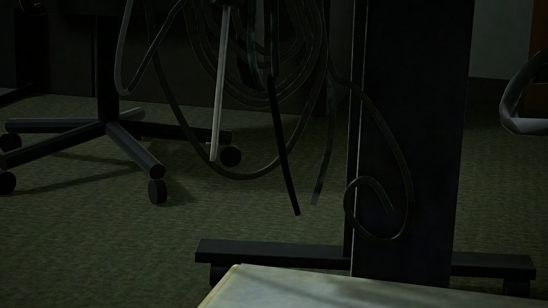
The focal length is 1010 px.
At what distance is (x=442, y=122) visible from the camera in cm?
79.6

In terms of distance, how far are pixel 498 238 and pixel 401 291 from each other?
1.498 metres

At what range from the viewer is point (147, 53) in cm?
70.4

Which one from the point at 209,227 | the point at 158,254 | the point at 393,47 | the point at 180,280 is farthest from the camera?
the point at 209,227

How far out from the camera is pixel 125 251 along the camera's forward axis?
6.581ft

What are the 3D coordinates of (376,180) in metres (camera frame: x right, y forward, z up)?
(0.082, 0.812, -0.021)

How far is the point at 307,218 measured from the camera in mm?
2237

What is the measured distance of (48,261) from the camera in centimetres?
194.3

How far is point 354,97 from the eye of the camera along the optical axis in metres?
1.740

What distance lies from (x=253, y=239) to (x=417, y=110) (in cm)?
132.5

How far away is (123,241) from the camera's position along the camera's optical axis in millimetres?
2065

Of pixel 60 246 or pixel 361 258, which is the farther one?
pixel 60 246

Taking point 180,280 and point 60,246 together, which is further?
point 60,246

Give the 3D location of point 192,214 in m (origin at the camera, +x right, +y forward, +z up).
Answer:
(-0.181, 2.238, -0.135)

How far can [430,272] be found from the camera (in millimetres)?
830

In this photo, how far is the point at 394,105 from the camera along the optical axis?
2.608ft

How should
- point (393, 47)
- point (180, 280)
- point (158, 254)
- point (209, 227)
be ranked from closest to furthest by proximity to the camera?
point (393, 47), point (180, 280), point (158, 254), point (209, 227)

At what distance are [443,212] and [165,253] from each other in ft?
4.094

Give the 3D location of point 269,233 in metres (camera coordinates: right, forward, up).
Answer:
(-0.010, 2.132, -0.168)

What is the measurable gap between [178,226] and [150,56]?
1.479 metres

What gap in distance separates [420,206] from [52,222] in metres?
1.477

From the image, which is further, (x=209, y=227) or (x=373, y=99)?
(x=209, y=227)

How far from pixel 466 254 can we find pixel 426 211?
3.499 ft
